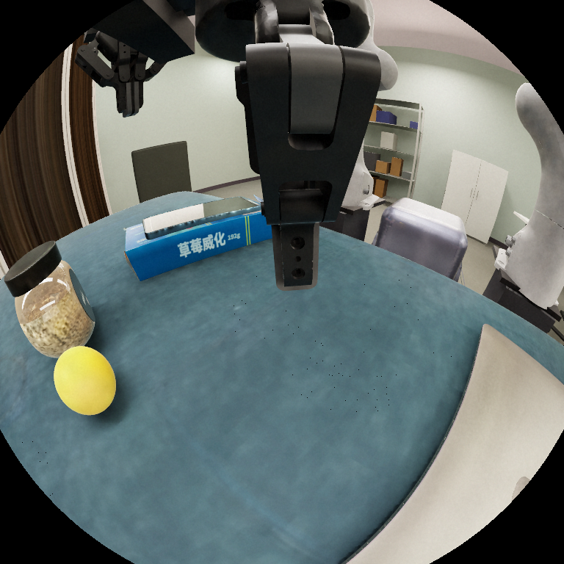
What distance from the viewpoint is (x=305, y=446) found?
0.347 feet

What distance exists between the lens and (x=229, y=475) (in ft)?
0.291

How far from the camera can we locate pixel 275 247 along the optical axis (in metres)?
0.103

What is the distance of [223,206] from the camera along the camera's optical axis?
0.968ft

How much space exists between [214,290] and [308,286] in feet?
0.455

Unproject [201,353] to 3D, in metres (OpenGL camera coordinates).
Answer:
(-0.064, -0.057, -0.161)

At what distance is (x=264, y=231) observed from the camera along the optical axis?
312mm

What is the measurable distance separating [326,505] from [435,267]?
46.2cm

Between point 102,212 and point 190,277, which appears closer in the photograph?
point 190,277

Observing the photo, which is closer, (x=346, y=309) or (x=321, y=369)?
(x=321, y=369)

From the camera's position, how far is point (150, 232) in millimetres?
224

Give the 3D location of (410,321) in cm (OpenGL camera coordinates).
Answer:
(12.7, -3.9, -18.9)

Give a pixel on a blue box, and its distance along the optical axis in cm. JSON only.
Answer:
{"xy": [193, 244], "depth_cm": 25.8}

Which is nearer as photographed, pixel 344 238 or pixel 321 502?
pixel 321 502

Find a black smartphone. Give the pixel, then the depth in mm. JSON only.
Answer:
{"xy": [185, 217], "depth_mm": 263}

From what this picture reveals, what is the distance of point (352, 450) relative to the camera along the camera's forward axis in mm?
101

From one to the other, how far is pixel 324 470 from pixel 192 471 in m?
0.078

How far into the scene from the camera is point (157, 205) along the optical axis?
0.524 m

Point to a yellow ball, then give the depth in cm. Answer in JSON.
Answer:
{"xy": [86, 381], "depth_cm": 8.6}

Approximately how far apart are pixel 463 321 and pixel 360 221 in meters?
0.382
